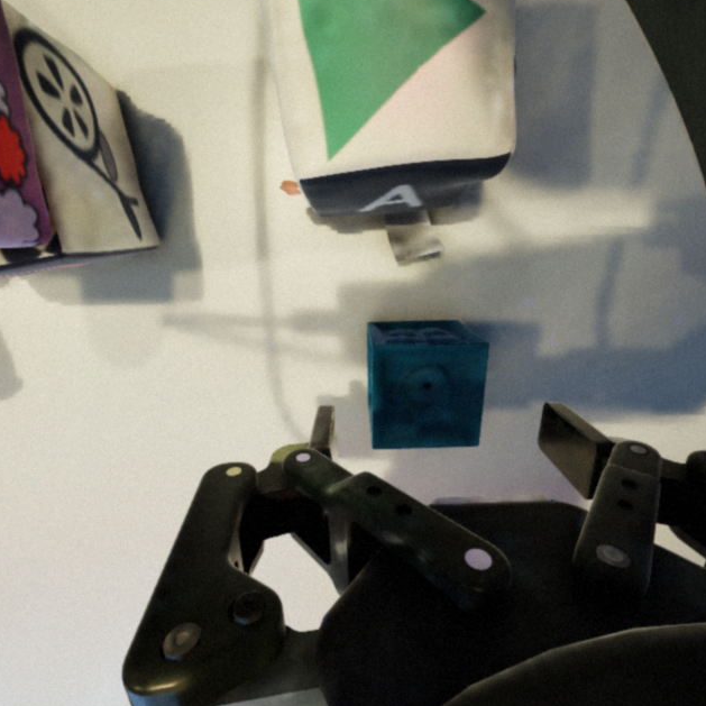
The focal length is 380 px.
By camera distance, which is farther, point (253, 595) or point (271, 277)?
point (271, 277)

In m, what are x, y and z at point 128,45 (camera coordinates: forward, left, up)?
(0.192, 0.102, 0.140)

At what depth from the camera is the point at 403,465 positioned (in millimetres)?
250

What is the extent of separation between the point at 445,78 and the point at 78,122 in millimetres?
136

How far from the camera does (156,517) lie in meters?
0.26

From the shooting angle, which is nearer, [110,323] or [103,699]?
[110,323]

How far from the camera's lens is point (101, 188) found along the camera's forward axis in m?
0.16

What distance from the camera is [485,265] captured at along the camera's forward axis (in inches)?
8.50

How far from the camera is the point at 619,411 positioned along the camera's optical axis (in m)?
0.24

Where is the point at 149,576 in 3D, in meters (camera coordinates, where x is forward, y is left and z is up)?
(0.274, 0.147, -0.164)

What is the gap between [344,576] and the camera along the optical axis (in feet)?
0.30

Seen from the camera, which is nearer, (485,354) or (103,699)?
(485,354)

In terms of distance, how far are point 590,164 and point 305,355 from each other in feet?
0.61

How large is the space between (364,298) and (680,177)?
0.599 feet

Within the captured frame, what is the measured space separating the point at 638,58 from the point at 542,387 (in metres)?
0.17

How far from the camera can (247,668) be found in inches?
2.29

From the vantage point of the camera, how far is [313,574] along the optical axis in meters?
0.27
